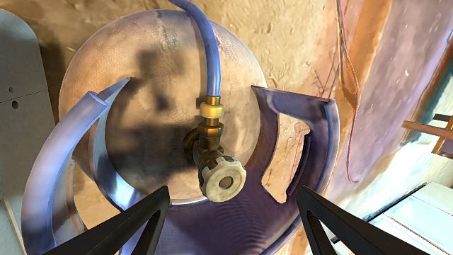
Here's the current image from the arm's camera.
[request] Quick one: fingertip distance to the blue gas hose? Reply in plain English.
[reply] Estimated at 11.2 centimeters.
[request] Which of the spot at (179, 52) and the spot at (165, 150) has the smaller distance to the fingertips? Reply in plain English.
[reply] closer: the spot at (165, 150)
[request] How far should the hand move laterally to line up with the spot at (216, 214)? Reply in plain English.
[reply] Best guess: 1.8 centimeters to the left.
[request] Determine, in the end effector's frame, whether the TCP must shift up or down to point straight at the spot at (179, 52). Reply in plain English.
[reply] It's up in the gripper's frame.
